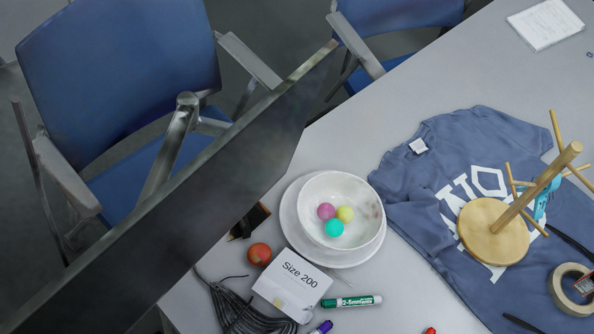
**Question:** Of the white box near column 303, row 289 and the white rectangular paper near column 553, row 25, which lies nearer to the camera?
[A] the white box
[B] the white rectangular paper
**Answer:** A

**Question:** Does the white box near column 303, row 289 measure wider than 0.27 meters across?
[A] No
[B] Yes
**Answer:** A

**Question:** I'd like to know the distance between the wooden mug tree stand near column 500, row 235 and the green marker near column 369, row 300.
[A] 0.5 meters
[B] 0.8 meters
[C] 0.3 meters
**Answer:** C

